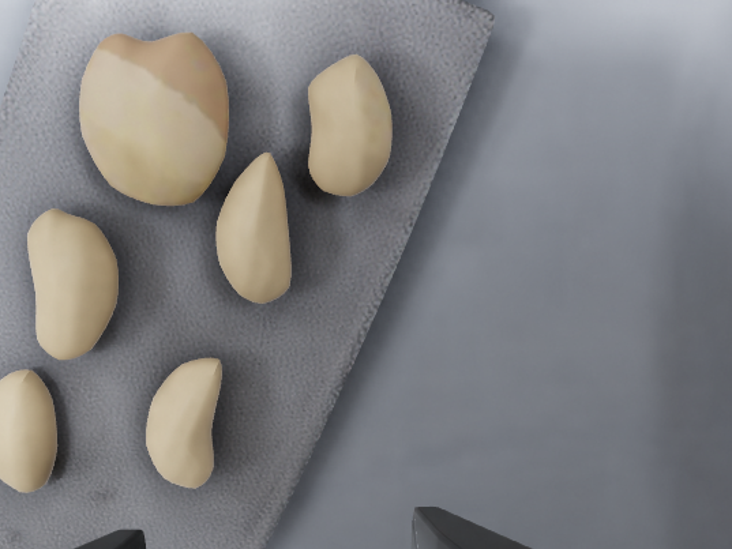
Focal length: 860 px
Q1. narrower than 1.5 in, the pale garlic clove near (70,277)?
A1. yes

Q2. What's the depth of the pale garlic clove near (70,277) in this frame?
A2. approximately 17.9 cm

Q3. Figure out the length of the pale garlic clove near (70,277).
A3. approximately 3.1 cm

